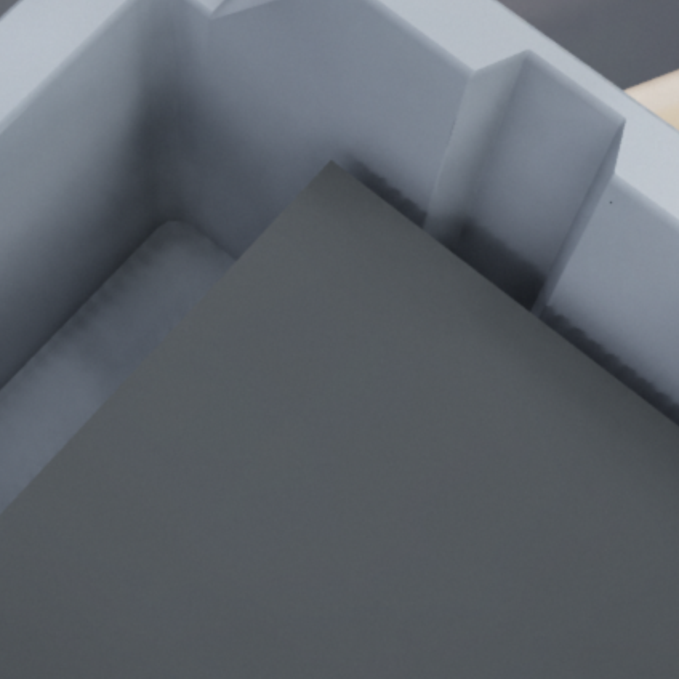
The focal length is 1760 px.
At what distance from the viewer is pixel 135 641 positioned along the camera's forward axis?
0.35m

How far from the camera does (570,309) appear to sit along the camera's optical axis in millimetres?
383

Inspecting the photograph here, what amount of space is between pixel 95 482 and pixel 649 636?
115 mm

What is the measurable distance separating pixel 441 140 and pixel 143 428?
0.283 feet

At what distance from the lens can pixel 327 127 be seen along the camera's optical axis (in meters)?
0.40

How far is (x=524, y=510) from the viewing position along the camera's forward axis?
36.5cm

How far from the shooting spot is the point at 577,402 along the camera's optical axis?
37.3 centimetres

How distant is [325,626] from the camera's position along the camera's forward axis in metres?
0.35

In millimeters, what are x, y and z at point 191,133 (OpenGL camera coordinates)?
(-38, 53, -450)

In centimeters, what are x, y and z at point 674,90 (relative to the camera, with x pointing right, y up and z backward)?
(10.0, 7.5, -52.8)

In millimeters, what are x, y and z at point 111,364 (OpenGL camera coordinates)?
(-63, -7, -484)

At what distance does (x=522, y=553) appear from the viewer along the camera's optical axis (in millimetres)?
362

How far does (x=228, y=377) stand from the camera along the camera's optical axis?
37.1cm

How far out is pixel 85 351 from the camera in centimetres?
48.5
